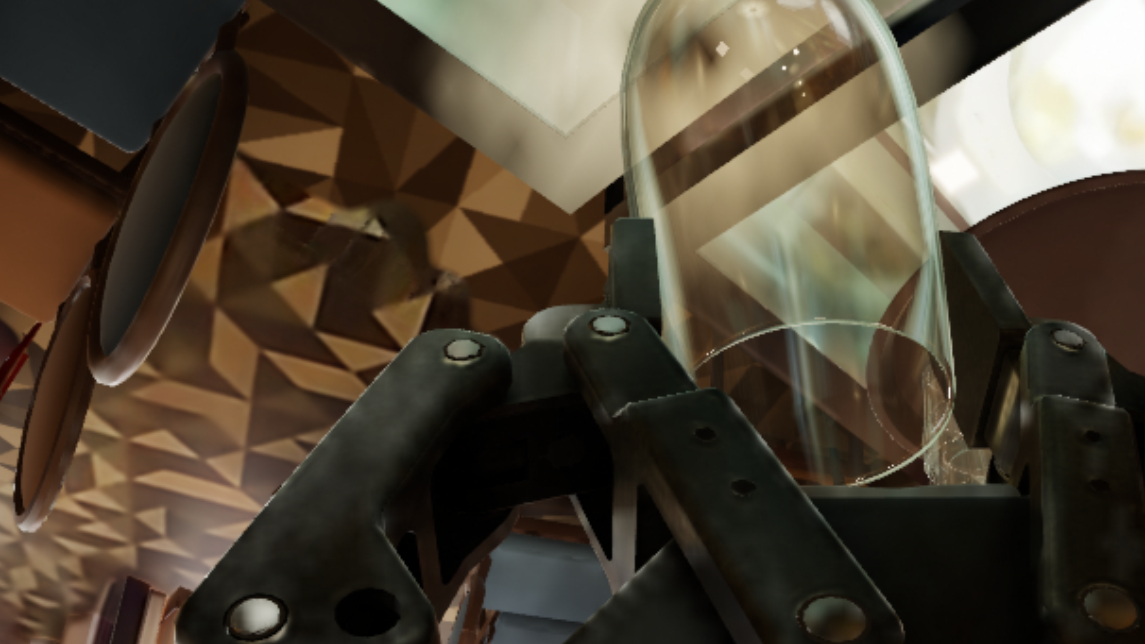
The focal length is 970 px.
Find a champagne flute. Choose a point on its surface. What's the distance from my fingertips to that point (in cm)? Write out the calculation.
Where the fingertips would meet: at (789, 265), depth ≈ 17.0 cm
Champagne flute: at (802, 174), depth ≈ 14.3 cm
Forward = object depth - fingertip depth = 14.3 - 17.0 = -2.7 cm
Right of the fingertips ≈ -0.2 cm
Down from the fingertips ≈ -1.1 cm
Straight-line distance = √(forward² + right² + down²) = √((-2.7)² + (-0.2)² + (-1.1)²) = 2.9 cm
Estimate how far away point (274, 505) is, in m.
0.091
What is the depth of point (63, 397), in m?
1.431
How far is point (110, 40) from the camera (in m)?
1.269
